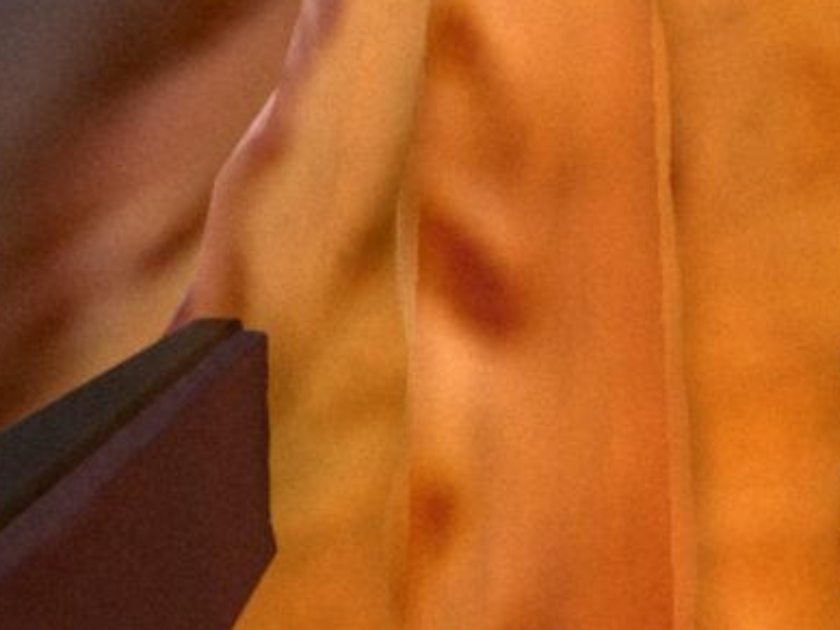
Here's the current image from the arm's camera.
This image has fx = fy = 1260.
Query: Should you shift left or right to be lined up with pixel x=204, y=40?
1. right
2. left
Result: 2. left
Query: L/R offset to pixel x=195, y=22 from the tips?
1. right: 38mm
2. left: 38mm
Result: 2. left: 38mm
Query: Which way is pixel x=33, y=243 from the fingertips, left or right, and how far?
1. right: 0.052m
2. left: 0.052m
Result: 2. left: 0.052m
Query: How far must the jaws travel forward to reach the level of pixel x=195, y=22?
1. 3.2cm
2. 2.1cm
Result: 2. 2.1cm
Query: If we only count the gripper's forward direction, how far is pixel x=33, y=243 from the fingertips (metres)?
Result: 0.006m.
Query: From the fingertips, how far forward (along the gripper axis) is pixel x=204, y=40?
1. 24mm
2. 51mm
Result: 1. 24mm
